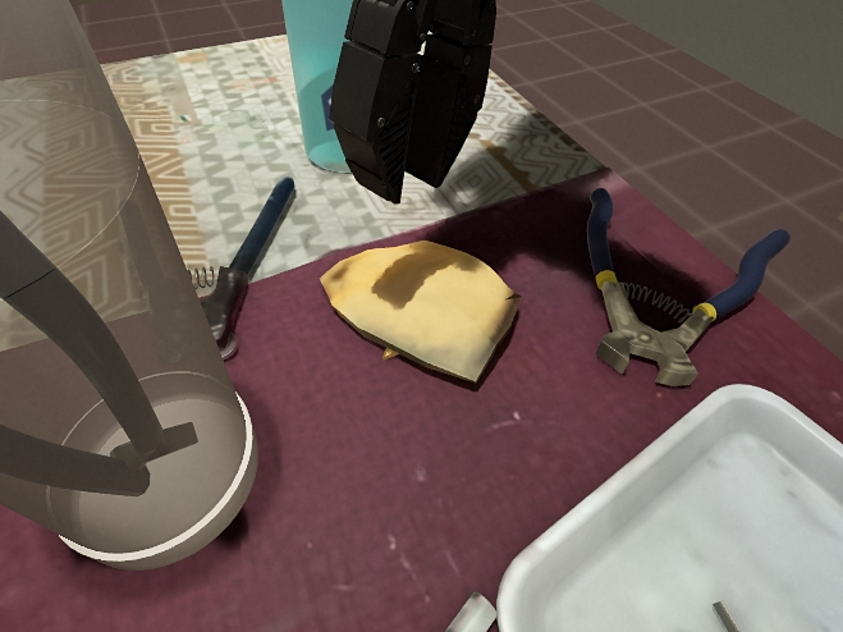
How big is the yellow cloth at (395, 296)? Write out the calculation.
True size ≈ 13.7 cm
Edge pixels: (323, 275), (508, 330)
Size in pixels = √((508 − 323)² + (330 − 275)²) = 193 px
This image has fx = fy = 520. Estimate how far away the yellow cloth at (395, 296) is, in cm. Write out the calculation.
Depth = focal length × true size ÷ size in pixels = 520 × 13.7 ÷ 193 = 36.9 cm
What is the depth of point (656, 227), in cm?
43.5
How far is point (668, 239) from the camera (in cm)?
42.4
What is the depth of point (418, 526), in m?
0.269
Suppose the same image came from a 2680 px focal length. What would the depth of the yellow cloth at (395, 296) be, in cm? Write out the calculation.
Depth = focal length × true size ÷ size in pixels = 2680 × 13.7 ÷ 193 = 190.2 cm
